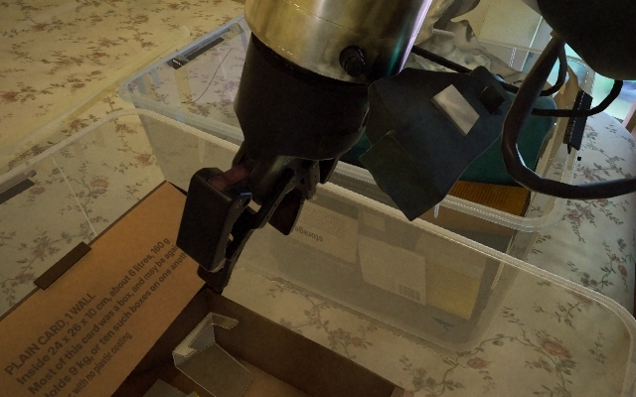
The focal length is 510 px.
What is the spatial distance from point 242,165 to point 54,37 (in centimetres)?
114.5

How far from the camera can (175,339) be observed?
60.3 centimetres

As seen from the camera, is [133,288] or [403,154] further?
[133,288]

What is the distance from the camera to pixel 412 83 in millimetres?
259

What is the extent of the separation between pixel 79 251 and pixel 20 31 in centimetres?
103.3

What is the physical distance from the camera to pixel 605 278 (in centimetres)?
78.1

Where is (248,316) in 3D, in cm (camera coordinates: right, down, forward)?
(-7.7, 13.2, 57.7)

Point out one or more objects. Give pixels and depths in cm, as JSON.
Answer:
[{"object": "folded beige panels", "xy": [233, 375], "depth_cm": 61.1}]

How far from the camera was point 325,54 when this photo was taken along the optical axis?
0.763 feet

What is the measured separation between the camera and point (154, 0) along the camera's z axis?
4.617 feet

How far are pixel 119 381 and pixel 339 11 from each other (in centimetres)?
31.7

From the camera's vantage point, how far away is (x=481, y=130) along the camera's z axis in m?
0.259

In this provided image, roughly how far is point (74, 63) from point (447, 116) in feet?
3.603

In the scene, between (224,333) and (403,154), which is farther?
(224,333)

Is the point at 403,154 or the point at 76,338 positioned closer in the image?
the point at 403,154

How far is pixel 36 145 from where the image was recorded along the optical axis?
0.917 m

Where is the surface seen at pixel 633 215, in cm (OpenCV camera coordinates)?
(55.8, 3.1, 90.9)

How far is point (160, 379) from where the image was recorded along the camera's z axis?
57.8cm
